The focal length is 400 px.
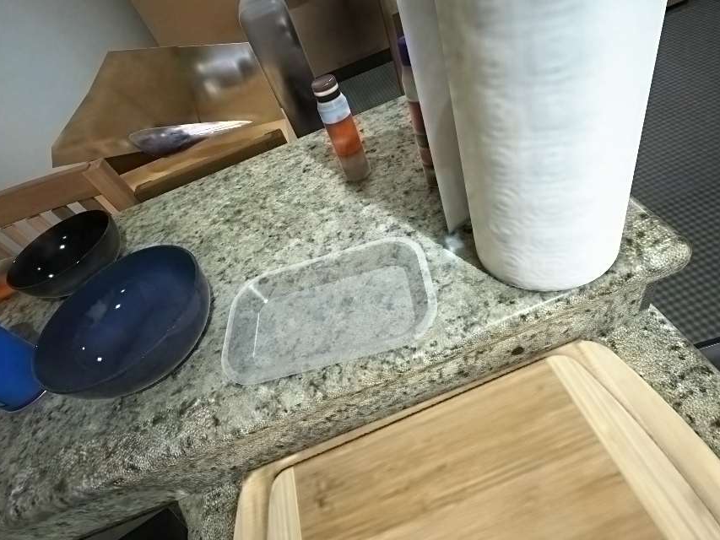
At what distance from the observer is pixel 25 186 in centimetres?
73.7

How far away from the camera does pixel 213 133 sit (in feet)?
3.564

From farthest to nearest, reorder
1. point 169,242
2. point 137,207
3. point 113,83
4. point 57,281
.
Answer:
point 113,83
point 137,207
point 169,242
point 57,281

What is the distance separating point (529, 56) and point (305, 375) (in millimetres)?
317

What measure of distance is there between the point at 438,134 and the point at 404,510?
342 mm

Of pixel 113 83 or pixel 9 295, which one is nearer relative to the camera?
pixel 9 295

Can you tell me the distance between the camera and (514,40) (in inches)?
8.49

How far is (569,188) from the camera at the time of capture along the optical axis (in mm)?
275

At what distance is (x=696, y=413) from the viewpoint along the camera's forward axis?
1.177 feet

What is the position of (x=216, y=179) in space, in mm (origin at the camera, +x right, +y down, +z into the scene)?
(-248, -158, 720)

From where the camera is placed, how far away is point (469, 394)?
40.9 centimetres

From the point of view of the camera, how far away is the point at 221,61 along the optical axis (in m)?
1.140

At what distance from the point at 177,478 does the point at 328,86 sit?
47.1cm

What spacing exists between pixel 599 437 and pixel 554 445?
0.040 m

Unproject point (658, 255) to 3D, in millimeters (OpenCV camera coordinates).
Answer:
(274, -14, 353)

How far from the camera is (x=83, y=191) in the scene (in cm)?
75.8

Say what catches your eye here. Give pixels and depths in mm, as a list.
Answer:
- slim cylindrical bottle (354, 170): 566 mm
- dark blue bowl (131, 339): 502 mm
- clear plastic container (402, 297): 415 mm
- black bowl (69, 246): 675 mm

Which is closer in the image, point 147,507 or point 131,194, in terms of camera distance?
point 147,507
